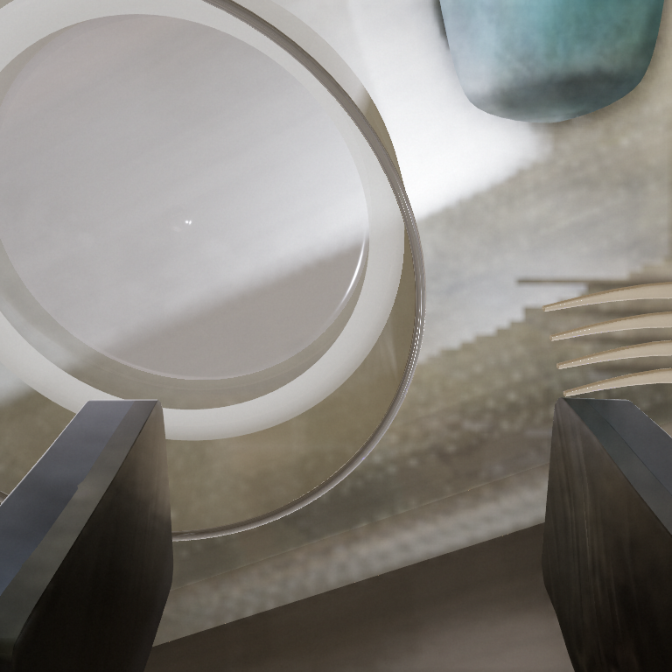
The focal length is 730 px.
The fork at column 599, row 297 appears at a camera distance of 6.3 inches.
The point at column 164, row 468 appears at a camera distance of 2.9 inches.
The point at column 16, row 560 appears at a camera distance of 1.8 inches.
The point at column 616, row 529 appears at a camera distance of 2.3 inches.
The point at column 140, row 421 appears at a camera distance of 2.6 inches.
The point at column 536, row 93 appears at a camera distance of 5.5 inches.
